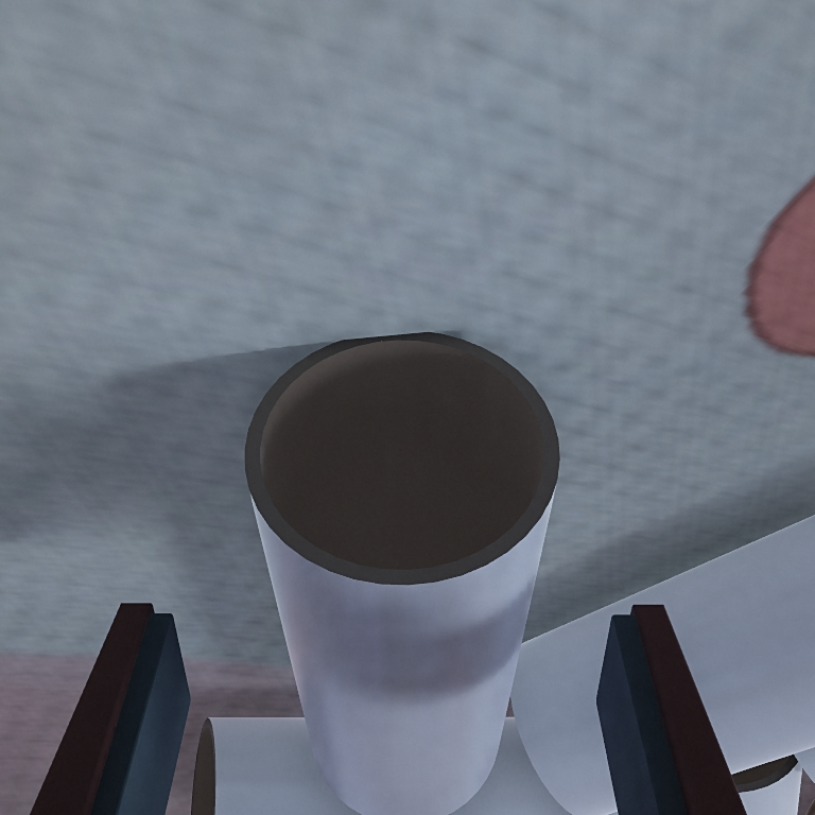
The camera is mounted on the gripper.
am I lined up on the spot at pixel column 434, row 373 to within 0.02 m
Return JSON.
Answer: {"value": false}
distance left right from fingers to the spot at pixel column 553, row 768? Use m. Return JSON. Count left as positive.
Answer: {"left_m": -0.032}
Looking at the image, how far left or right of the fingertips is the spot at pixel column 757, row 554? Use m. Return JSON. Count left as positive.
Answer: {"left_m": -0.071}
